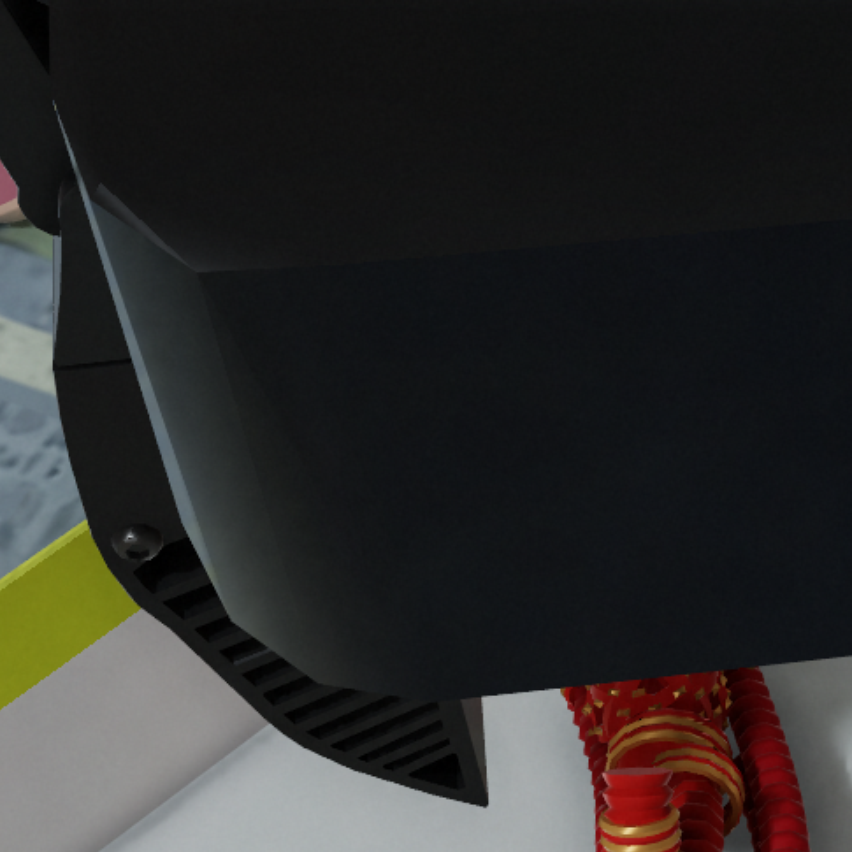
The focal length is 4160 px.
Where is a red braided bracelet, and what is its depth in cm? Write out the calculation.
Pixel: (642, 805)
Edges: (595, 846), (804, 807)
Size in the image = √((804 − 595)² + (846 − 807)²) = 213 px
Actual size ≈ 1.9 cm
Depth = focal length × actual size / size in the image = 4160 × 1.9 / 213 = 37.1 cm
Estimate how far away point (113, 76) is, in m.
0.13
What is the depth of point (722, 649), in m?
0.15
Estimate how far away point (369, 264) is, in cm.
12.9
